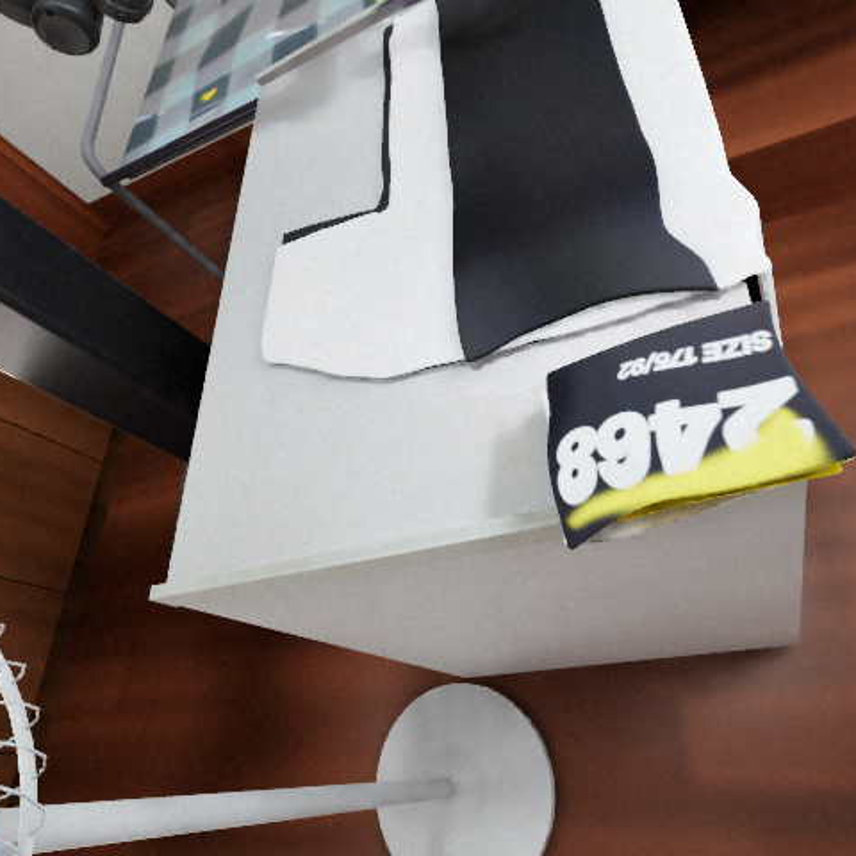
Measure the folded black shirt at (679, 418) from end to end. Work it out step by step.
Actual span: about 16.5 cm
Edges: (547, 461), (802, 380)
Apparent span = sqrt((802 - 547)^2 + (461 - 380)^2) = 268 px
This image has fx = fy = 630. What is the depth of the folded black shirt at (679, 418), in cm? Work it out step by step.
Depth = focal length * actual span / apparent span = 630 * 16.5 / 268 = 38.8 cm
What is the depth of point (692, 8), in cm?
141.0
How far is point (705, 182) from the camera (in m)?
0.546
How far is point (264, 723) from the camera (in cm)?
136.5
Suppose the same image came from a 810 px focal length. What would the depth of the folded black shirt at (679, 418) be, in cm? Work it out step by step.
Depth = focal length * actual span / apparent span = 810 * 16.5 / 268 = 49.9 cm
